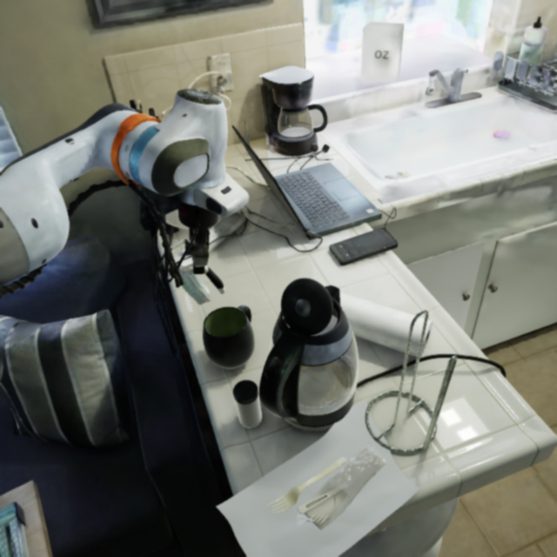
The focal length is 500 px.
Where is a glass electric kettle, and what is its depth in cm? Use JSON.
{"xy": [317, 372], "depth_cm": 81.0}
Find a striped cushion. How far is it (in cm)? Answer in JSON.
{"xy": [75, 376], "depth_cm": 135.8}
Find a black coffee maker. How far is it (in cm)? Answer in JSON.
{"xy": [278, 88], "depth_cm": 158.9}
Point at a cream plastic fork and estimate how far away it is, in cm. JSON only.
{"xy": [292, 498], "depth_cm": 82.8}
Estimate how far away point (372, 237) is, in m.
1.321
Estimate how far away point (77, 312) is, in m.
1.657
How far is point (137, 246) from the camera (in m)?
1.961
